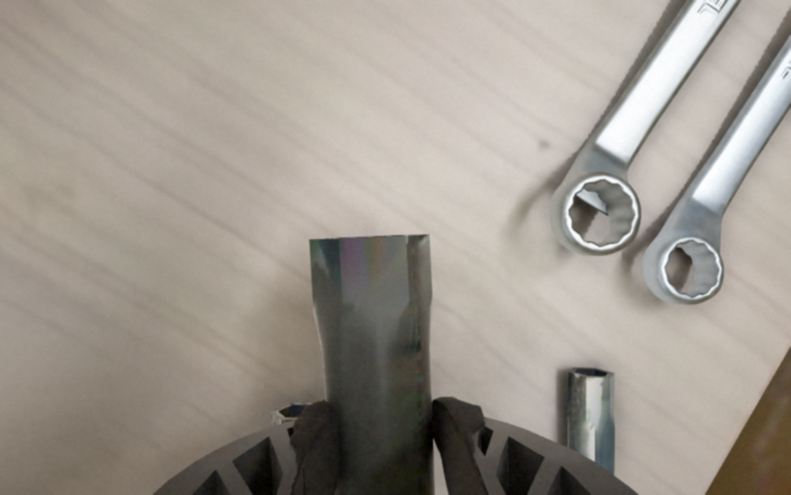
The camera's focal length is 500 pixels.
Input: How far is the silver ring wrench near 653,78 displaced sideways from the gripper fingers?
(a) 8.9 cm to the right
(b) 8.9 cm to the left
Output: a
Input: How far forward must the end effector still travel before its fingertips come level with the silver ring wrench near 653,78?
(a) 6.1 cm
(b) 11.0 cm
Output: a
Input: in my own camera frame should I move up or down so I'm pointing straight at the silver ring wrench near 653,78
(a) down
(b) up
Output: b
